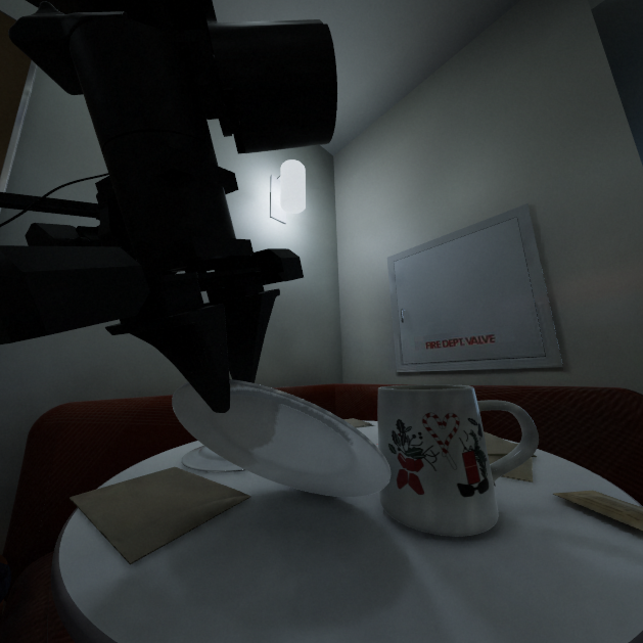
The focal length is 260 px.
Prompt: Give an estimate of the distance between the large white plate at (310, 444) and the tan packet at (623, 508). Give it in centimetres.
Response: 26.0 cm

Prompt: What distance is the large white plate at (310, 444) from the camera at (centimetres)?
Response: 21.5 cm

Prompt: What's the camera depth reading for the brown paper at (181, 507) (centimetres)?
Response: 24.5 cm

Prompt: Length of the straight line joining the point at (641, 188) and the point at (260, 544) (centimetres)?
Response: 155.2 cm

Prompt: At what distance from the camera does the tan packet at (623, 508) appear (centimetres)?
Response: 21.2 cm

Prompt: Please compute the straight-line distance between the white mug at (423, 493) and the brown paper at (181, 507). Give it in centimetres.
Response: 21.9 cm

Prompt: How far does the camera sit from the white mug at (423, 493) (centimetres)?
Response: 20.0 cm

